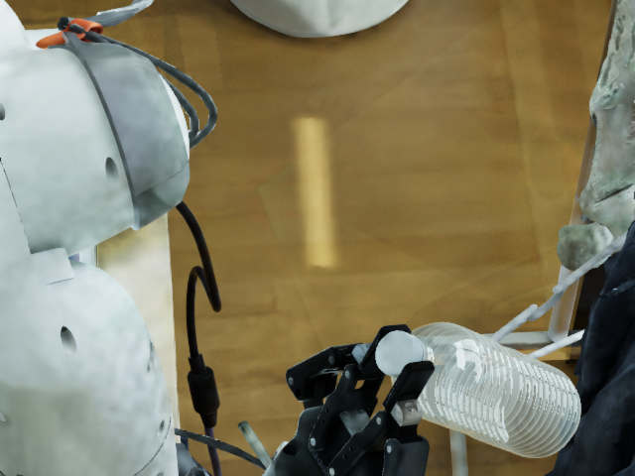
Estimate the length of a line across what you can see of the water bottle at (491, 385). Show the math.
True span ≈ 6.4 cm
Edge pixels: (472, 437), (507, 347)
Span in pixels = √((507 − 472)² + (437 − 347)²) = 97 px
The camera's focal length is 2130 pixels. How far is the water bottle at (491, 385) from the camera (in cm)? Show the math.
Depth = focal length × true span ÷ span in pixels = 2130 × 6.4 ÷ 97 = 140.5 cm
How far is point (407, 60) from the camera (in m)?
2.969
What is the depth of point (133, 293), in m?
1.874
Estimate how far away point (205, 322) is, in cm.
271.7
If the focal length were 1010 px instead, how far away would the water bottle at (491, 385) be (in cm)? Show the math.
Depth = focal length × true span ÷ span in pixels = 1010 × 6.4 ÷ 97 = 66.6 cm
